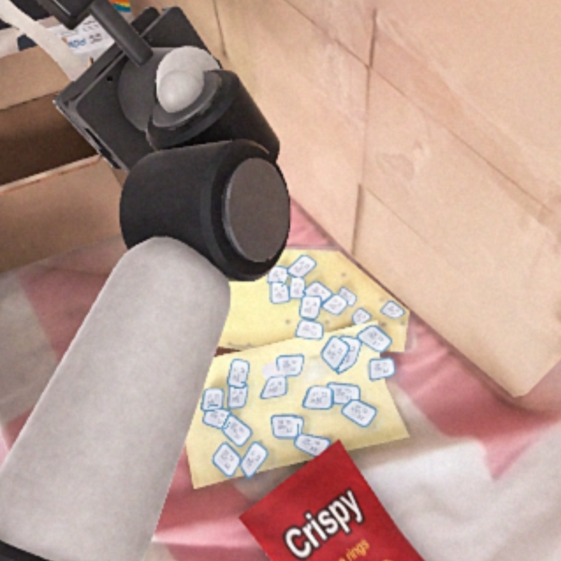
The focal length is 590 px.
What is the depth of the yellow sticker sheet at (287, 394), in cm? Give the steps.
Real size ≈ 11.5 cm
Edges: (276, 343), (303, 460)
Size in pixels = √((303 − 276)² + (460 − 343)²) = 120 px
Distance = focal length × real size ÷ size in pixels = 590 × 11.5 ÷ 120 = 56.5 cm
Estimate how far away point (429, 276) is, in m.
0.54
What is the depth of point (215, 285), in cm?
24.5
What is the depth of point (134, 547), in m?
0.20
